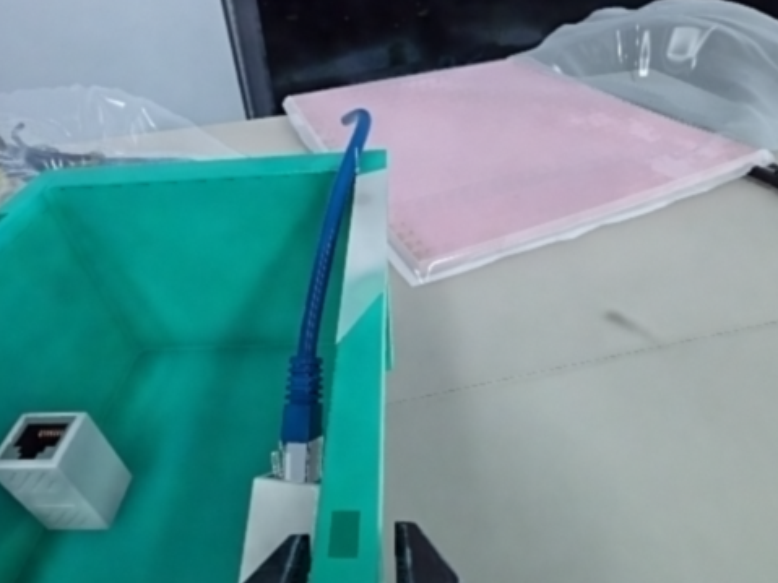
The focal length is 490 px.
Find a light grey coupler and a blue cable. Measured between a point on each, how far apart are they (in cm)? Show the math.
Light grey coupler: pixel (62, 468), depth: about 12.7 cm
Blue cable: pixel (301, 462), depth: about 11.8 cm
Gap across the image: about 6.3 cm
Depth gap = 12.7 - 11.8 = 0.9 cm
Total distance = sqrt(gap across the image^2 + depth gap^2) = sqrt(6.3^2 + 0.9^2) = 6.4 cm
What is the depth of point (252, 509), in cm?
11.4
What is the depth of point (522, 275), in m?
0.300
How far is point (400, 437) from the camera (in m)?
0.215
